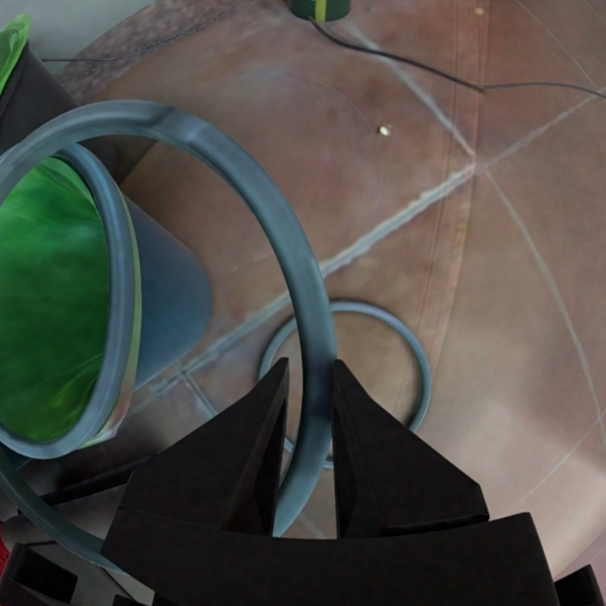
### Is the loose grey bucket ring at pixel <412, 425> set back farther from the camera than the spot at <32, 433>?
yes

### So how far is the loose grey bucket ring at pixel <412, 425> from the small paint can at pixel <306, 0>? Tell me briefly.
Around 30.9 in, point to point.

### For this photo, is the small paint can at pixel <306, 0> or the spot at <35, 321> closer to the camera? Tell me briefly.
The spot at <35, 321> is closer to the camera.

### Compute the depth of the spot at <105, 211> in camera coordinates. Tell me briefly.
The camera is 6.5 in from the spot at <105, 211>.

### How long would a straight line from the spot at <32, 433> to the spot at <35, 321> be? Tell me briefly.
The distance is about 7.0 in.

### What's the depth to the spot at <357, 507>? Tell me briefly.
2.2 in.

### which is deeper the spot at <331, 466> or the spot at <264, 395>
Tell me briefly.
The spot at <331, 466>.

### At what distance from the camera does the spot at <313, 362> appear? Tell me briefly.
It's roughly 4.4 in from the lens.

